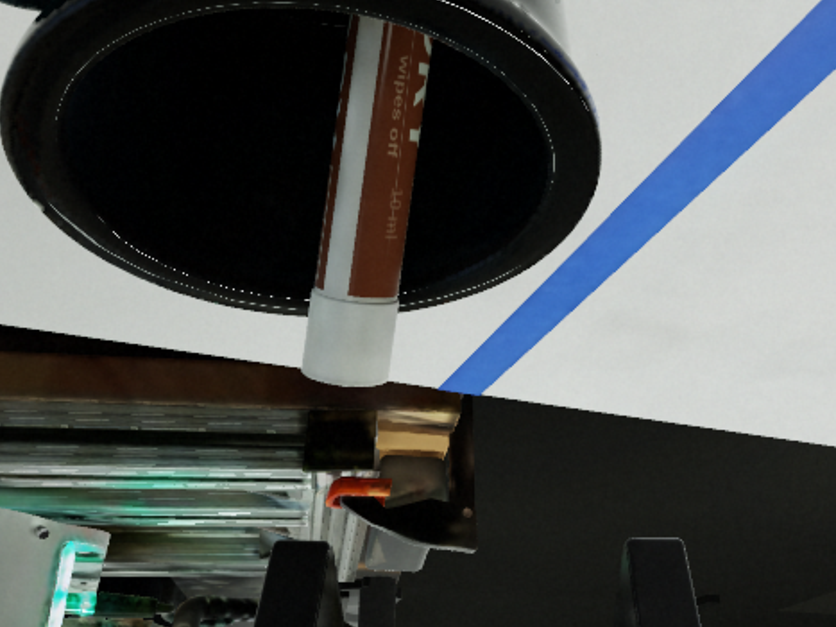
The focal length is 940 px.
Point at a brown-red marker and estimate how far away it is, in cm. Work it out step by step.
Location: (398, 63)
Edge pixels: (326, 197), (409, 208)
Size in pixels = √((409 - 326)² + (208 - 197)²) = 84 px
Physical size ≈ 1.7 cm
Distance from the camera = focal length × physical size / size in pixels = 940 × 1.7 / 84 = 19.0 cm
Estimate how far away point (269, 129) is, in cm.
22.2
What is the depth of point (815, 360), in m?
0.46
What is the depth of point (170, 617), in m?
0.66
